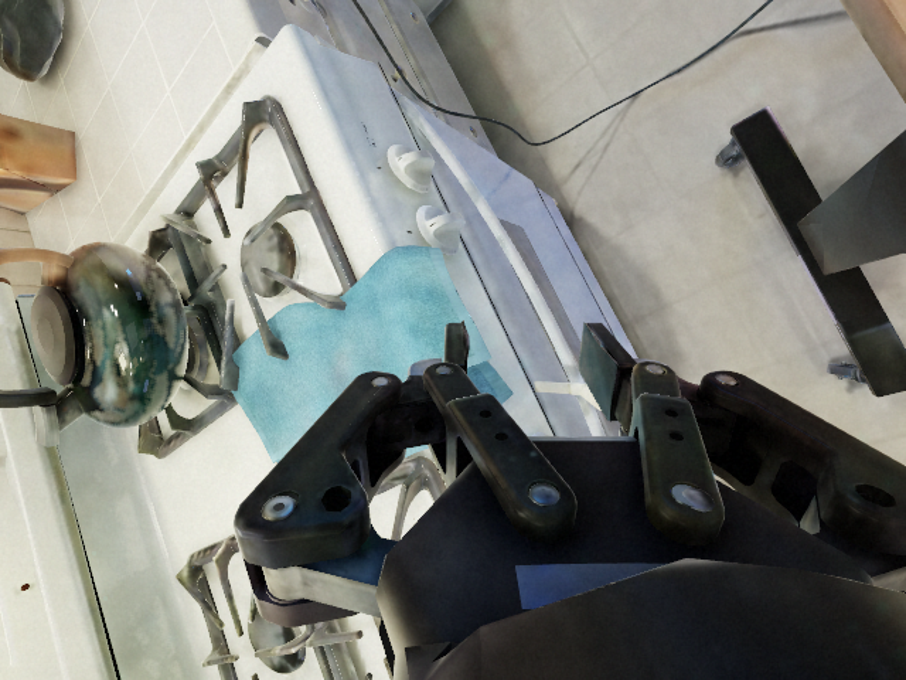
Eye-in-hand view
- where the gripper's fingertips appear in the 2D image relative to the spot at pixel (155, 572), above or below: above
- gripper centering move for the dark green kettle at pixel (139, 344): 34.9 centimeters to the left; 11.5 centimeters down
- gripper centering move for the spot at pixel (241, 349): 26.7 centimeters to the left; 14.0 centimeters down
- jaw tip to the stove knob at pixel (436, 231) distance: 26.8 centimeters
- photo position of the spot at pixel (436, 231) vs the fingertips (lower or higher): higher
